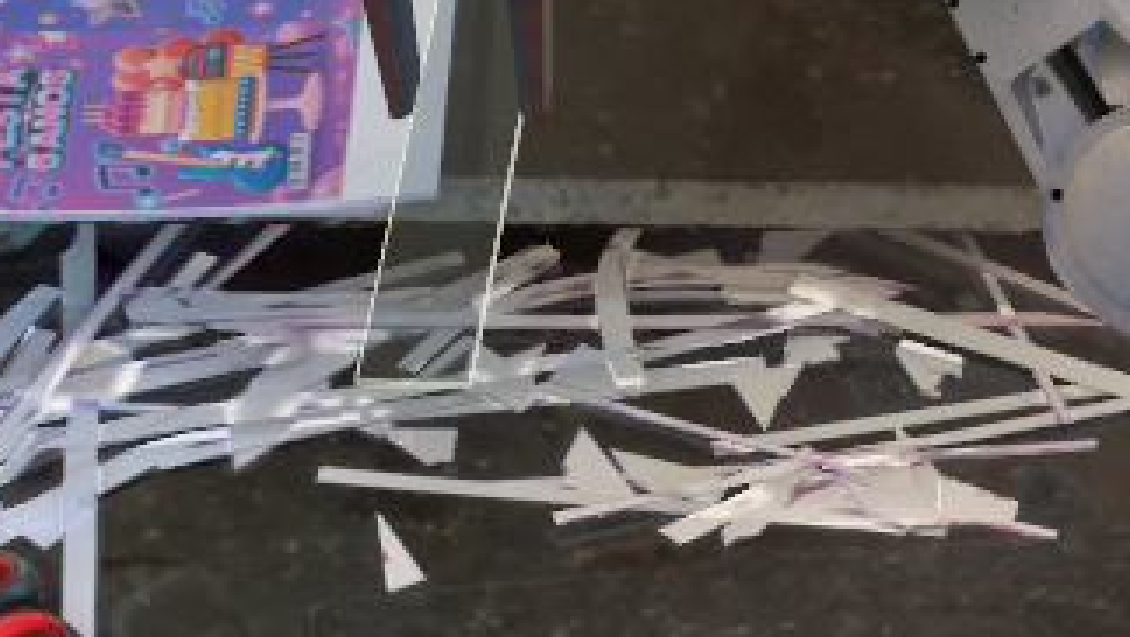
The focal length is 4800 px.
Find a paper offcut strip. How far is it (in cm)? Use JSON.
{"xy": [117, 344], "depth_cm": 161.8}
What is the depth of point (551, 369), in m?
1.58
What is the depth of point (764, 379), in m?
1.58
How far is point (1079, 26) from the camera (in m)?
1.24
